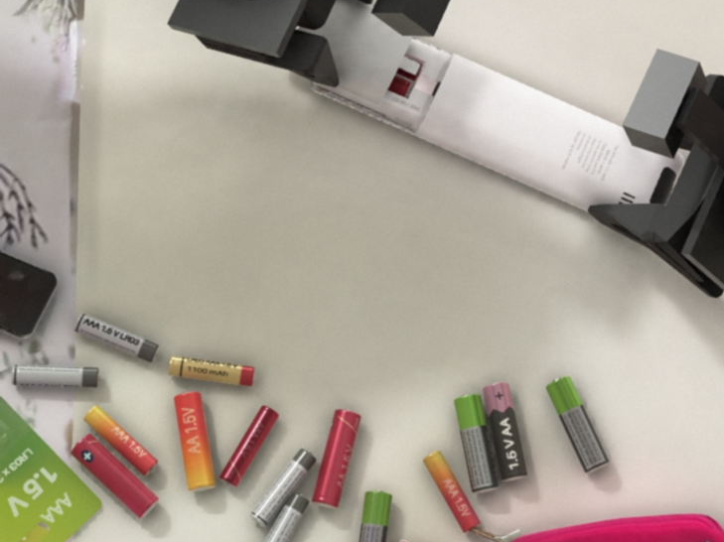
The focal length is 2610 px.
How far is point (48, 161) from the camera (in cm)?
135.2
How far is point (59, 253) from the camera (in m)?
1.34
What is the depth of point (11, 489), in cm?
130.4
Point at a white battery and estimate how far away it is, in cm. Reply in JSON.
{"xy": [278, 490], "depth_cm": 130.8}
